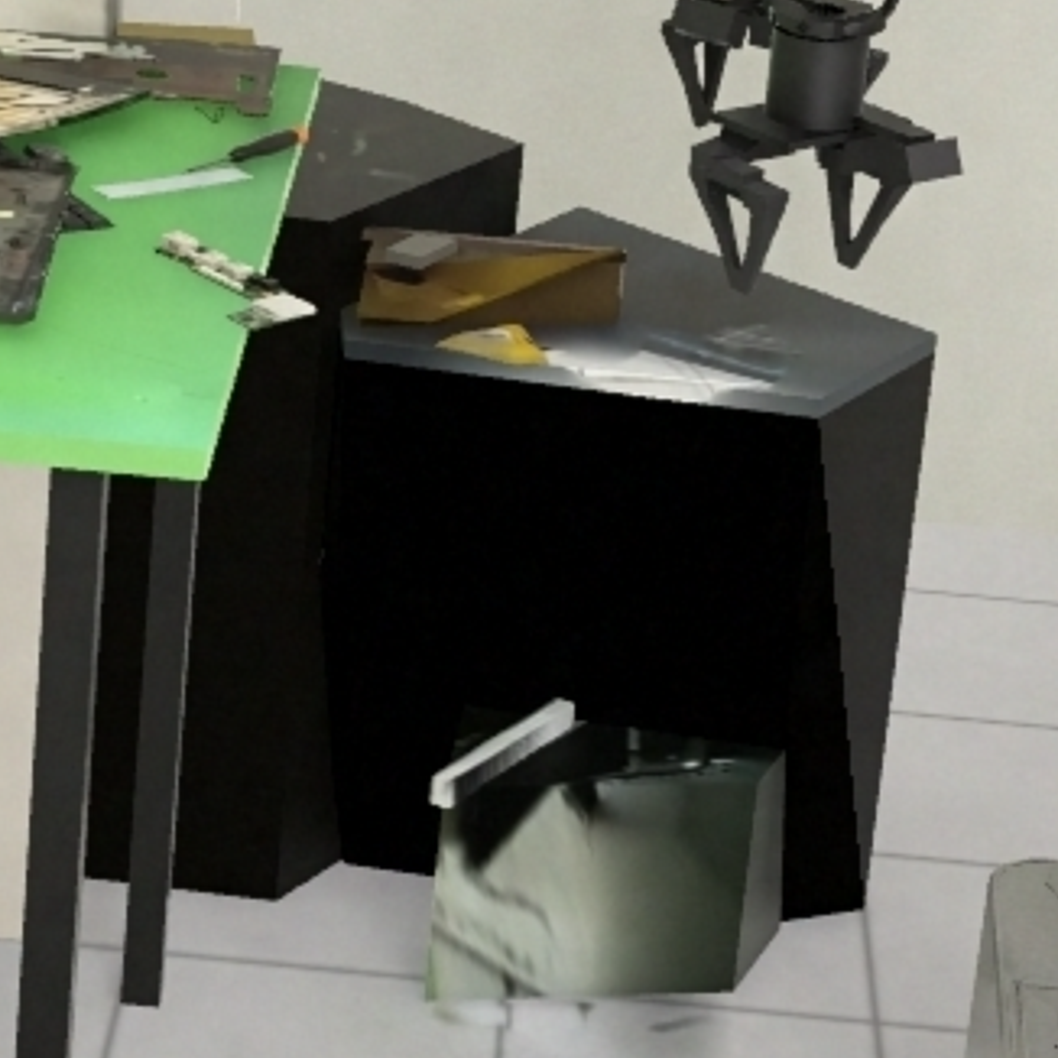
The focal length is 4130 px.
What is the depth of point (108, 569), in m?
3.26
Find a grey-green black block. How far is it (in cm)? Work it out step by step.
Location: (517, 890)
Opposite edges: (603, 995), (608, 723)
Span in pixels = √((608 − 603)² + (995 − 723)²) = 272 px
Actual span ≈ 21.1 cm
Distance = focal length × actual span / span in pixels = 4130 × 21.1 / 272 = 320.4 cm
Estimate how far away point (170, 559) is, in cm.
304.3
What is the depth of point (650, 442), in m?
3.13
